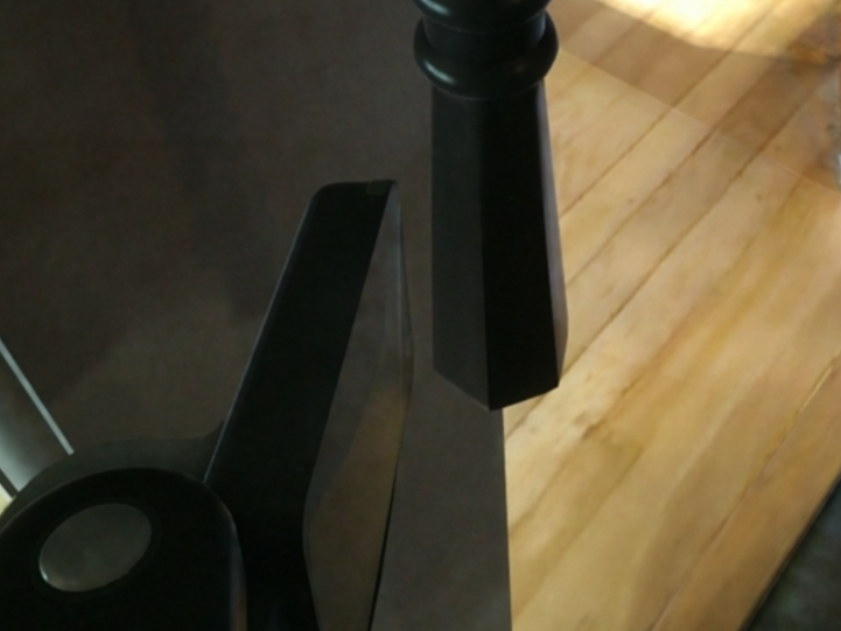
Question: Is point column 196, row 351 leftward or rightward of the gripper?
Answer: left

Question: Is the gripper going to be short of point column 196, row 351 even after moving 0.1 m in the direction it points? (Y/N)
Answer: N

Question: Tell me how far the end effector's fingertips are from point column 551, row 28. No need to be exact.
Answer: 0.03 m

